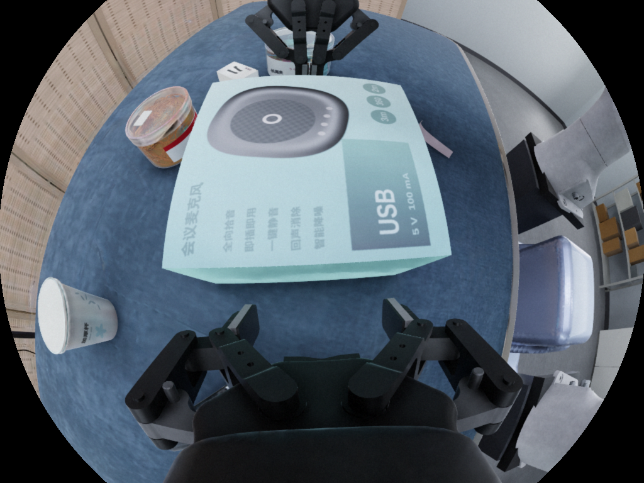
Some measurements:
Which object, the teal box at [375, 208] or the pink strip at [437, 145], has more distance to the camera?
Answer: The pink strip.
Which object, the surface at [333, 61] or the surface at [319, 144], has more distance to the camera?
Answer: The surface at [333, 61].
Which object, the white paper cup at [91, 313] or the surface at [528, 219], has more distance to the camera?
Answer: The surface at [528, 219].
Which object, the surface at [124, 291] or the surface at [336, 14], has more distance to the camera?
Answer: The surface at [124, 291].
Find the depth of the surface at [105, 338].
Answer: 14.5 cm.
